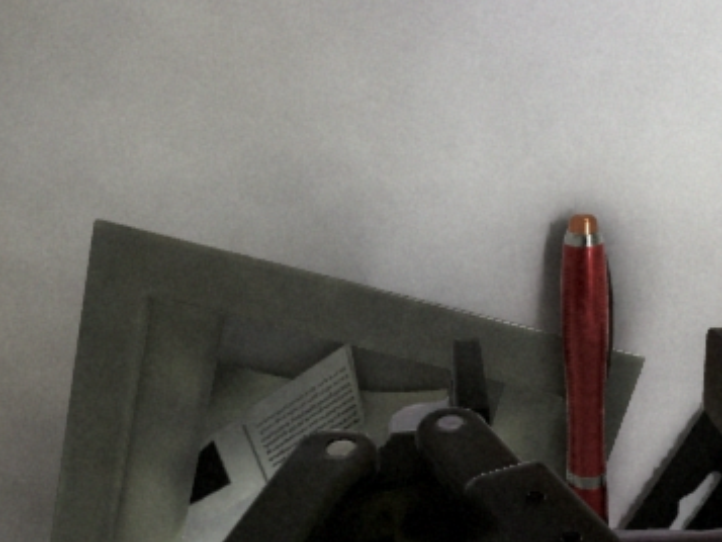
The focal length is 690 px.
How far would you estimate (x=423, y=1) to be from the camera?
0.581 ft

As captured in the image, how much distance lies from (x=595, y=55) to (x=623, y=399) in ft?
0.336

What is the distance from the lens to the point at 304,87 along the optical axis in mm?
189

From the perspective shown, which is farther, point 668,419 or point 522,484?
point 668,419

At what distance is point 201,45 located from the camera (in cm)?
18.9

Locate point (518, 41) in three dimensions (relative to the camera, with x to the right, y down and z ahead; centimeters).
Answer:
(4.2, -6.1, 17.7)

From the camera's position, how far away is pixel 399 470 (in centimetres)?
11.7

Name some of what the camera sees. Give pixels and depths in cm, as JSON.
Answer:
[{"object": "red pen", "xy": [587, 356], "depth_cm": 18.7}]

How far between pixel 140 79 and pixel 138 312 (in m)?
0.067

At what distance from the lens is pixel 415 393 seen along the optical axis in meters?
0.405

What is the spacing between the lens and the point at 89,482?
23.5 centimetres

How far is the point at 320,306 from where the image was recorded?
0.678ft

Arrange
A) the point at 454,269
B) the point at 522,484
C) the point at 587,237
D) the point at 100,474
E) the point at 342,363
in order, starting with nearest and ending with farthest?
the point at 522,484
the point at 587,237
the point at 454,269
the point at 100,474
the point at 342,363

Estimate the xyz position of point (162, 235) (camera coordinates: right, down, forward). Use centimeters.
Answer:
(-5.5, -1.0, 20.7)

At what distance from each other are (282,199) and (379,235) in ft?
0.095

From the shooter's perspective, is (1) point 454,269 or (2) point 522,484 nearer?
(2) point 522,484

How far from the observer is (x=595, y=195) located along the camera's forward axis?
186mm

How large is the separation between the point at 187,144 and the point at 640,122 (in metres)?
0.125
